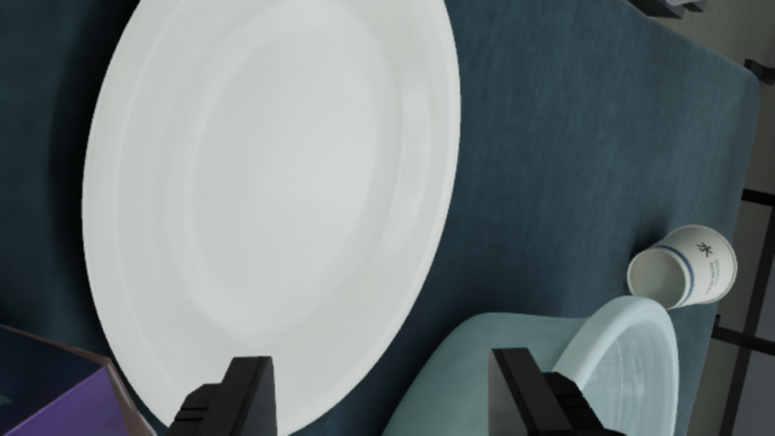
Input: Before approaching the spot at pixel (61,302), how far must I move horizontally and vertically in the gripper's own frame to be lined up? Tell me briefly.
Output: Move 9.8 centimeters left and 1.2 centimeters down.
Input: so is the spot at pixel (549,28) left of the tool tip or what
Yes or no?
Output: No.
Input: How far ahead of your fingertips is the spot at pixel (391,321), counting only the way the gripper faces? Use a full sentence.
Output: Along the gripper's pointing direction, the spot at pixel (391,321) lies ahead of the fingertips by 22.5 centimeters.
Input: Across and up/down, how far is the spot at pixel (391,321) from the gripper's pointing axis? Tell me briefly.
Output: It's 0.7 centimeters right and 5.9 centimeters down.
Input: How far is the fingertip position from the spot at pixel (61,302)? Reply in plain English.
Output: Distance from the fingertips to the spot at pixel (61,302): 14.6 centimeters.
